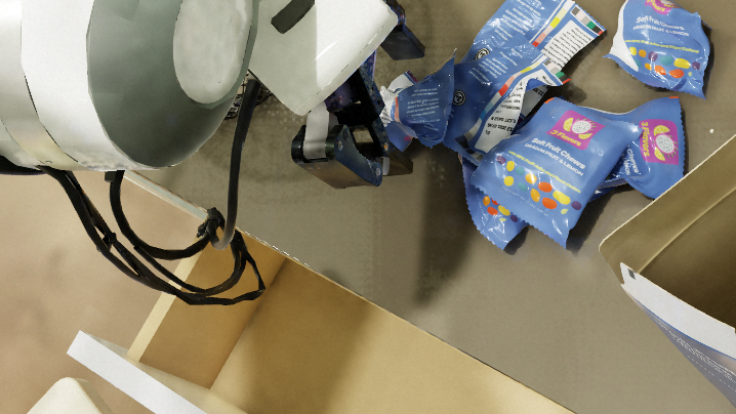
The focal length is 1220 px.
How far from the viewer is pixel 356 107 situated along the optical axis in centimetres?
68.0

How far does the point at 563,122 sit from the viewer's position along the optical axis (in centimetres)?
70.5

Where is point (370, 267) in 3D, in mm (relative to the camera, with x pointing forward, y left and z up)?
(753, -2, -38)

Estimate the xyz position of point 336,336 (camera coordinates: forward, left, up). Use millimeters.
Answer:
(945, 24, -100)

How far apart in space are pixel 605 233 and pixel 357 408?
0.295m

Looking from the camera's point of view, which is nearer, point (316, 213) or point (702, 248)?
point (702, 248)

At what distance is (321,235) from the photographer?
2.537ft

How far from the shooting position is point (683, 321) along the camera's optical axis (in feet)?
1.439

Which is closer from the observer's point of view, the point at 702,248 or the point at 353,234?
the point at 702,248

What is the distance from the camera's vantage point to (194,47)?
1.502 ft

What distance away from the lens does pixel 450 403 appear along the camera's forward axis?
893 mm

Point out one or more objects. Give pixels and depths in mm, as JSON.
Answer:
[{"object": "blue packet", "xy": [423, 100], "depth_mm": 736}]

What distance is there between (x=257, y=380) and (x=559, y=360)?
1.106ft

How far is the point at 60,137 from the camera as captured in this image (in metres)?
0.459

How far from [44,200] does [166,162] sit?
1.649 m

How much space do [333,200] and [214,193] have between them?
0.089 m

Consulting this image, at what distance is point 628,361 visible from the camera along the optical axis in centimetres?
67.3

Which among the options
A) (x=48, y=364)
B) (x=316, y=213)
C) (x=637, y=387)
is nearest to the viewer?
(x=637, y=387)
